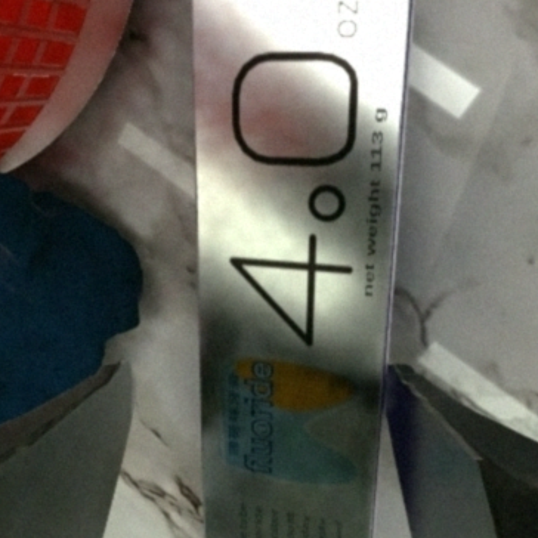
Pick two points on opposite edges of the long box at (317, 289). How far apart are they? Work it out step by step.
Physical size ~ 4.6 cm
Edges: (198, 289), (393, 289)
Size in pixels = 393 - 198 = 195 px
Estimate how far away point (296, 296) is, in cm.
12.3
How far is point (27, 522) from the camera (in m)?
0.090
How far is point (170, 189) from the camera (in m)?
0.167
